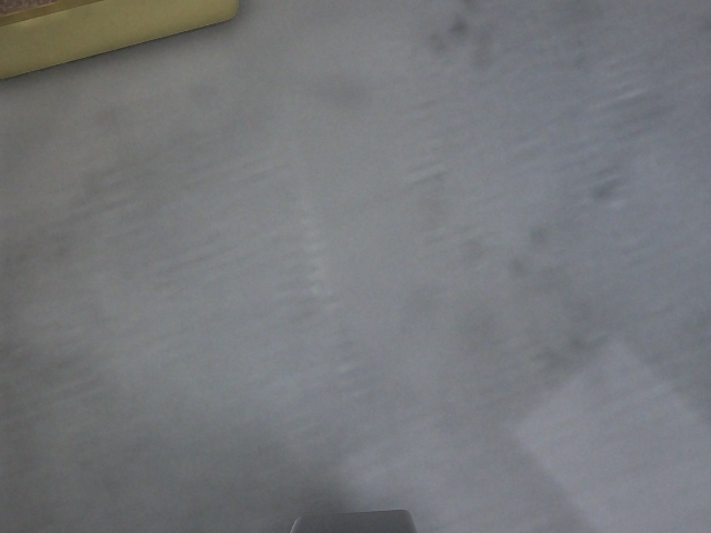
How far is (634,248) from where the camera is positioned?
0.474ft

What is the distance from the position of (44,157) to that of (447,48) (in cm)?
9.5

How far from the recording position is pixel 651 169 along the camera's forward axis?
14.7 centimetres

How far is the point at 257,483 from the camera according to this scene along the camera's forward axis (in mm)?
137

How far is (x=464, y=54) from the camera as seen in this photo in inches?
5.94

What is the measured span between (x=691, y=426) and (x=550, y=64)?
0.280 ft

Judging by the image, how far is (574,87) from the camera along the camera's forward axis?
0.150m

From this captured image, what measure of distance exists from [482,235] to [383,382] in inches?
1.53

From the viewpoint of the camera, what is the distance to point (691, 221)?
0.145 meters

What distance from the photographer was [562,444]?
138 millimetres

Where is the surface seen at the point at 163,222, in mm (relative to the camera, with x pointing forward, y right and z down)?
(145, -42, -10)

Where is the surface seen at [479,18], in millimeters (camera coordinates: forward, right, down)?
(152, 29, -58)

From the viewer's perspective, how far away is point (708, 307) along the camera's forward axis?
0.468 feet

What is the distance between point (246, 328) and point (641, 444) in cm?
8.8

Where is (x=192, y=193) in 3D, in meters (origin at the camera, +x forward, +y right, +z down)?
(0.146, -0.036, -0.016)

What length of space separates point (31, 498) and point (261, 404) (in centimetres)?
5.1

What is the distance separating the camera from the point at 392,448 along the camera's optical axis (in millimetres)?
138

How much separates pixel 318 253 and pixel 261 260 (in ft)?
0.041
